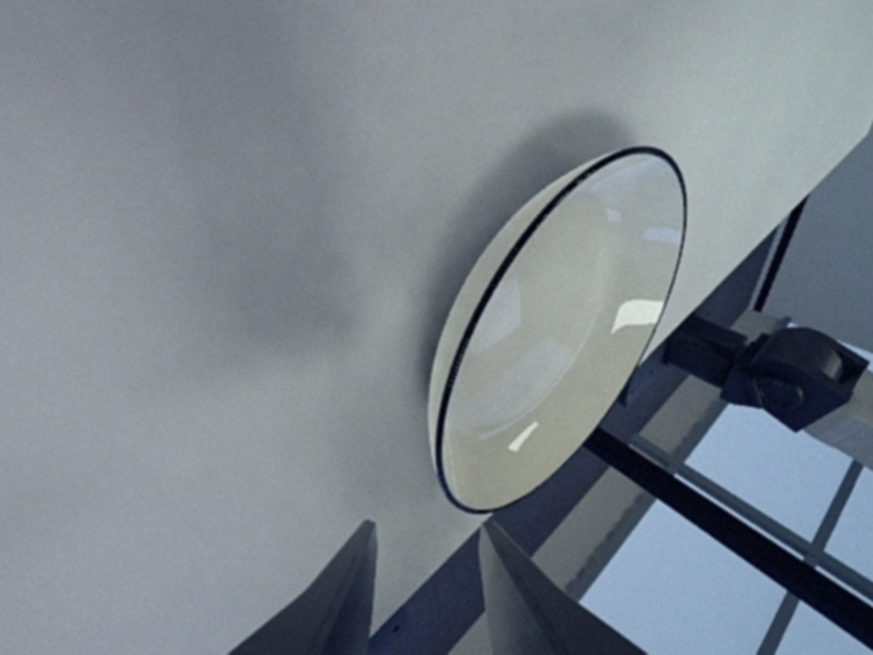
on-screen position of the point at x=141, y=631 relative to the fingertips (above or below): Below.
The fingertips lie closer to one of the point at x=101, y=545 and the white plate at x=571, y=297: the point at x=101, y=545.
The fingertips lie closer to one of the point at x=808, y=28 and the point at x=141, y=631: the point at x=141, y=631.
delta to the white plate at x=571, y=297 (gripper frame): 7.7 cm to the right / 1.7 cm down / 13.6 cm forward.
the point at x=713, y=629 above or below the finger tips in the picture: Below.
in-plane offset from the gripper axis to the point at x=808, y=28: 28.9 cm to the right / 10.5 cm up.
